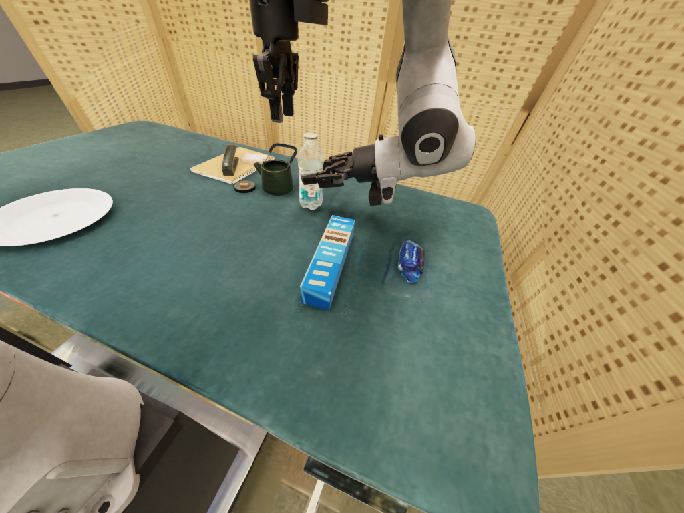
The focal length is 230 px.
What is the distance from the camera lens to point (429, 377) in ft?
1.103

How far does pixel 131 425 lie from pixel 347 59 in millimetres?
1015

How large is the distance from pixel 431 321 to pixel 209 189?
0.640m

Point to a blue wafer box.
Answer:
[322, 294]

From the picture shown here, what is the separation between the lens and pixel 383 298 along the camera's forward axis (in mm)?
428

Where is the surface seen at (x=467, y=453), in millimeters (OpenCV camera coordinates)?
(149, 234, 278)

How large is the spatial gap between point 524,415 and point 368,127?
917mm

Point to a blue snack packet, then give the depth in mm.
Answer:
(408, 258), 472 mm

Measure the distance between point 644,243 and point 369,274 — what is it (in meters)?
0.413

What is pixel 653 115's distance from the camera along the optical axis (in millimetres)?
369

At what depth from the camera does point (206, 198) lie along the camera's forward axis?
0.608 metres

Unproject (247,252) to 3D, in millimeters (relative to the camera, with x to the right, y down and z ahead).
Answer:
(-195, -9, 482)

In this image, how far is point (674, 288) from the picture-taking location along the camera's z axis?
301mm

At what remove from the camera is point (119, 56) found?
856mm

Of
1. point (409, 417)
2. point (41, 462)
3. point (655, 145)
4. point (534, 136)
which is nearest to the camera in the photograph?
point (41, 462)

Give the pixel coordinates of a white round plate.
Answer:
[58, 214]

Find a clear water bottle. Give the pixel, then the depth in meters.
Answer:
(309, 161), 0.504 meters

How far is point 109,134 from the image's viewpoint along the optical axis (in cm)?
83.9

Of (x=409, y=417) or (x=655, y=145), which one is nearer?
(x=409, y=417)

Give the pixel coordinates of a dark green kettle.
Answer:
(278, 176)

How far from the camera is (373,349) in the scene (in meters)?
0.358

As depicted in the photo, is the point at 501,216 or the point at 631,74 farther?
the point at 501,216

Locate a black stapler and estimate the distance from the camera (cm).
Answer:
(228, 163), 66.8 cm
